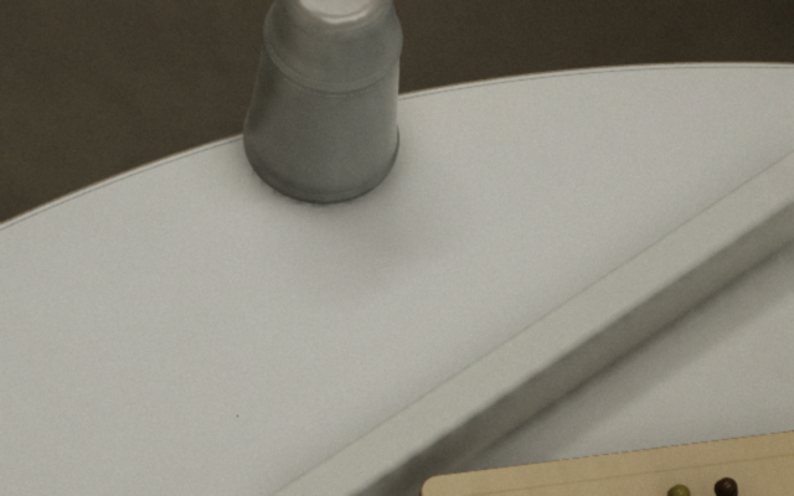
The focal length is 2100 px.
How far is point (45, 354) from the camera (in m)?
0.566
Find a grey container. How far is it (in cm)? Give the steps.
Position in the image: (310, 130)
Edges: (252, 98), (398, 103)
Apparent size = √((398 − 252)² + (103 − 98)²) = 146 px
Physical size ≈ 4.1 cm
Distance from the camera = focal length × physical size / apparent size = 2100 × 4.1 / 146 = 59.0 cm
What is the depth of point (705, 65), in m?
0.640
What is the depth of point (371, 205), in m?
0.602
